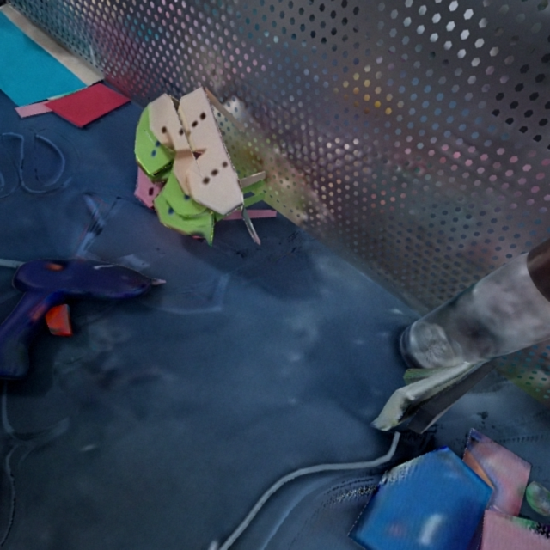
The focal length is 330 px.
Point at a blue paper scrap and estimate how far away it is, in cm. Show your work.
Location: (440, 485)
Endpoints: (379, 481), (472, 537)
Apparent span = sqrt((472 - 379)^2 + (537 - 481)^2) = 109 px
True span ≈ 9.7 cm
Distance = focal length * true span / apparent span = 330 * 9.7 / 109 = 29.4 cm
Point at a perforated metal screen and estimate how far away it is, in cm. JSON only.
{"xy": [463, 86], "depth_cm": 24.1}
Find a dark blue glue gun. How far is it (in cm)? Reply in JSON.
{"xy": [36, 288], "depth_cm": 29.0}
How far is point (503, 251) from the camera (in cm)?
29.8
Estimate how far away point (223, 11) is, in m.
0.311
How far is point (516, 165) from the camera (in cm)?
25.2
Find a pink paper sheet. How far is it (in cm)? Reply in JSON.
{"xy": [505, 479], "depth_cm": 32.6}
